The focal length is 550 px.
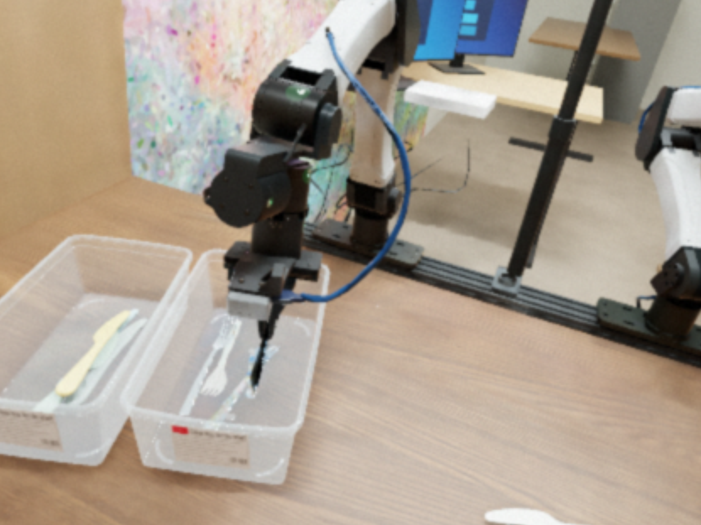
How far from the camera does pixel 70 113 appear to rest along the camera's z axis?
3.198ft

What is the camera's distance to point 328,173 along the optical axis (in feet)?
7.73

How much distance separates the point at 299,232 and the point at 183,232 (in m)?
0.49

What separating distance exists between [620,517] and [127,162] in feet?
3.51

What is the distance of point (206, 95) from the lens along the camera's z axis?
1369 millimetres

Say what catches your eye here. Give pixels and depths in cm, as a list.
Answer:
- light grey knife (70, 400): 63.3 cm
- white knife (529, 522): 57.9 cm
- silver fork (260, 363): 59.0 cm
- yellow knife (108, 331): 72.4 cm

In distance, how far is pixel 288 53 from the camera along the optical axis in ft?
5.58

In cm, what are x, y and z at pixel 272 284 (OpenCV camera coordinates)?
(-7.4, 2.0, 51.3)

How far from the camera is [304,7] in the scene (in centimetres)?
171.5

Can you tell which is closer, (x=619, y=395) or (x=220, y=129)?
(x=619, y=395)

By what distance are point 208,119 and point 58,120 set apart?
1.608ft

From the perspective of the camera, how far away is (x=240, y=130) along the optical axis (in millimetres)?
1572

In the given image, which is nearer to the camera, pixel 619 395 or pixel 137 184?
pixel 619 395

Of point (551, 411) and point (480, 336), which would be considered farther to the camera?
point (480, 336)

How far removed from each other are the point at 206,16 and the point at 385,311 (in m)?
0.87

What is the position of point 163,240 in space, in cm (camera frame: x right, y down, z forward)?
(-33.8, -4.0, 97.4)

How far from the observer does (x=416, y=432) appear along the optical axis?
67.0 cm

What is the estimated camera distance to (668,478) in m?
0.66
